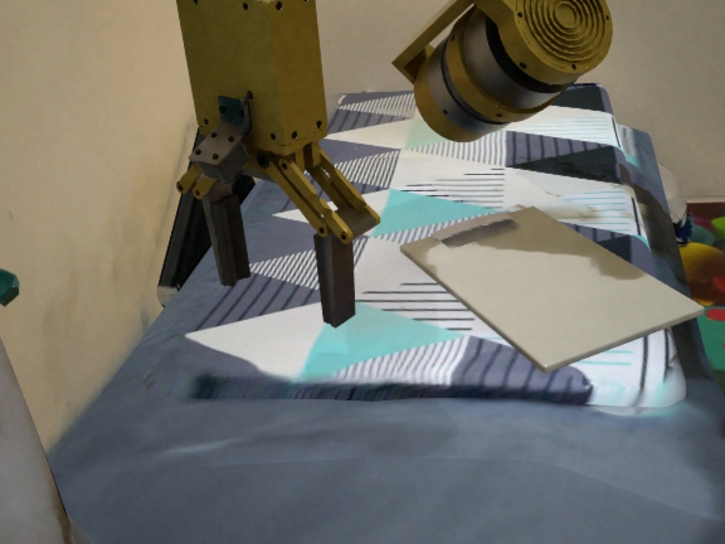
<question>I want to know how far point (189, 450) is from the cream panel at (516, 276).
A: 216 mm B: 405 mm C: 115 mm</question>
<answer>B</answer>
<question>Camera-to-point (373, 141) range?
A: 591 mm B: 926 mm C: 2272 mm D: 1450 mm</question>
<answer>D</answer>
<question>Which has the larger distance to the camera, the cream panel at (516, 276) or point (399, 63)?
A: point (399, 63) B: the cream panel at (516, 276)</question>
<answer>B</answer>
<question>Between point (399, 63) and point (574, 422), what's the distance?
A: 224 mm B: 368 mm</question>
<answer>B</answer>
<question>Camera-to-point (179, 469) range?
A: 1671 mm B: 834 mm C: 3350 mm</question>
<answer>B</answer>
